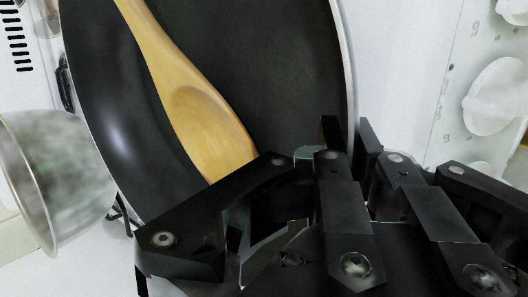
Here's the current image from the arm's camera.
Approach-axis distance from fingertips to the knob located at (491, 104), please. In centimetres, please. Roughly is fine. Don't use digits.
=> five centimetres
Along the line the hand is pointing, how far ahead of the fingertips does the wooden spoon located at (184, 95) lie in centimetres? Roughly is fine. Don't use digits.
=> seven centimetres
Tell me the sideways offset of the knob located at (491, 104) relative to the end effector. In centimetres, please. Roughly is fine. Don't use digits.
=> right by nine centimetres
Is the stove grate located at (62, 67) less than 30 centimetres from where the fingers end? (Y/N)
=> N
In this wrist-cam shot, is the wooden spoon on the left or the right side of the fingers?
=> left
